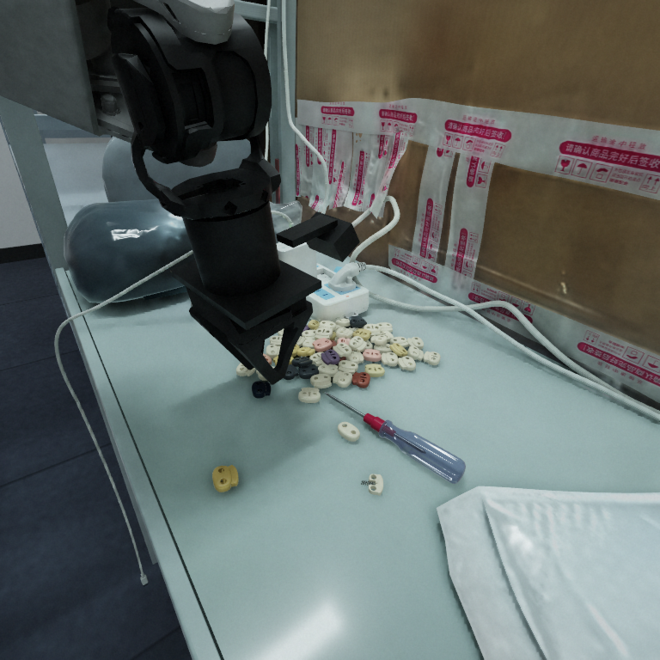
What's the depth to the white cables at (541,338)?
A: 0.410 m B: 0.261 m
A: 0.410 m
Find the depth of the charger cable at (143,577).
A: 0.454 m B: 1.078 m C: 1.661 m D: 0.700 m
D: 0.700 m
how about the point at (71,626), is it farther than 0.63 m from the camera
A: Yes B: No
A: Yes
Depth comparison between the point at (388,659) and the point at (545,533): which is farther?
A: the point at (545,533) B: the point at (388,659)
A: the point at (545,533)
how about the point at (540,314), is it farther than 0.2 m from the camera
A: No B: Yes
B: Yes
Estimate depth: the point at (246,266).
A: 0.253 m B: 0.122 m C: 0.059 m
A: 0.253 m
Tell me the distance between the white cables at (541,338) and the charger cable at (143,577).
A: 0.765 m B: 0.357 m
A: 0.765 m
How far into the scene is the point at (280,369), counting from the camera?
A: 0.331 m B: 1.197 m C: 0.629 m
A: 0.331 m
